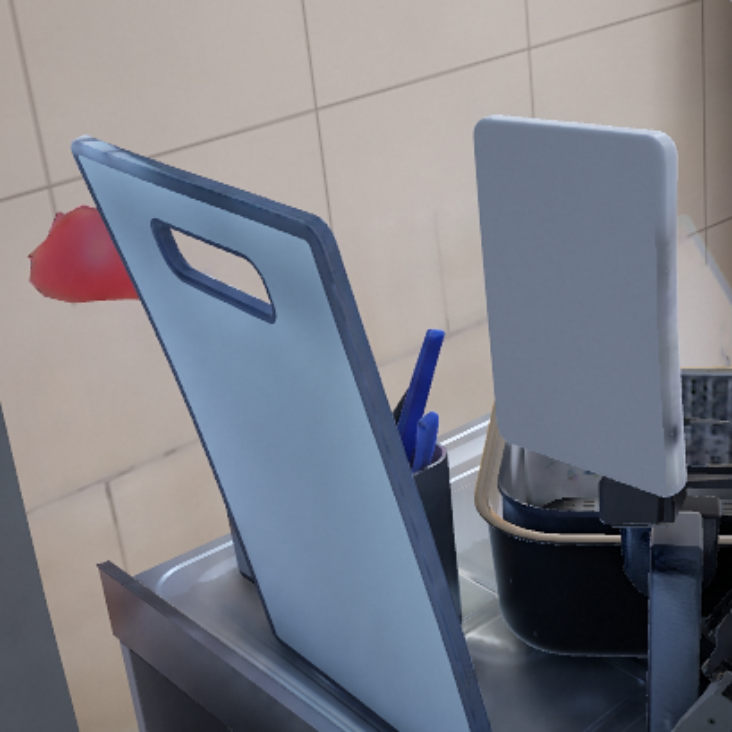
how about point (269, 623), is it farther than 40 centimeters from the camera Yep
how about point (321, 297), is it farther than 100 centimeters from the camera Nope
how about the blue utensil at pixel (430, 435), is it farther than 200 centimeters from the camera Nope
